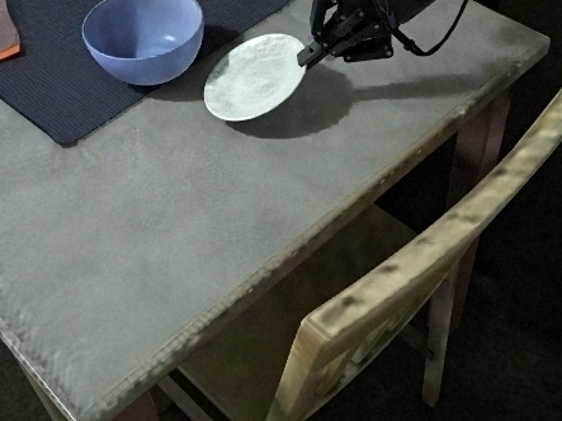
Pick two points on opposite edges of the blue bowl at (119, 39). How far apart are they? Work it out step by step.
Physical span: about 14.8 cm
Opposite edges: (82, 36), (202, 36)
Span in pixels = 202 - 82 = 120 px
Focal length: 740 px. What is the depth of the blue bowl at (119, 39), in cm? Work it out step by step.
Depth = focal length * physical span / span in pixels = 740 * 14.8 / 120 = 91.3 cm
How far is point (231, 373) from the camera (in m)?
1.006
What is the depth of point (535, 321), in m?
1.557
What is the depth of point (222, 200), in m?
0.818
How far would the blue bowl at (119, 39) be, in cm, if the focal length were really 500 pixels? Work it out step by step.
Depth = focal length * physical span / span in pixels = 500 * 14.8 / 120 = 61.7 cm
